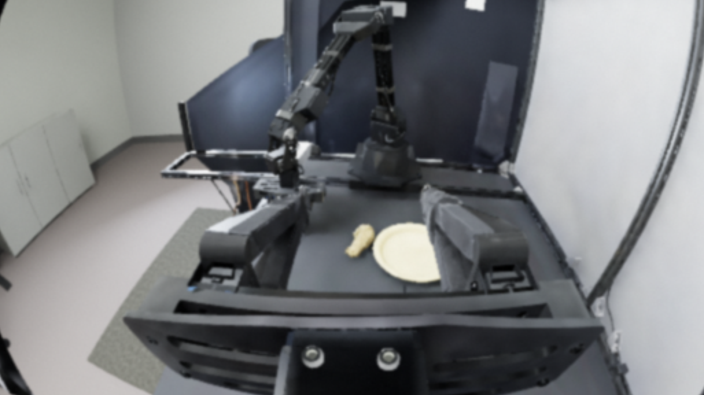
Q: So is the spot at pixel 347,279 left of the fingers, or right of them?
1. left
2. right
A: 1
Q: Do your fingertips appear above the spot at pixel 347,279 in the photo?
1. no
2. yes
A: 2
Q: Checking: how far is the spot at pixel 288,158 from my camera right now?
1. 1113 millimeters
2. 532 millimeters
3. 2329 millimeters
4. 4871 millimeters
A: 2
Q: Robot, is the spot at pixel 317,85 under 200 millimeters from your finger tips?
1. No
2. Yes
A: 1
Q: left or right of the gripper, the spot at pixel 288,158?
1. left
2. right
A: 1
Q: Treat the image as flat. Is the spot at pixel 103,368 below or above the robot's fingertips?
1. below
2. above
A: 1
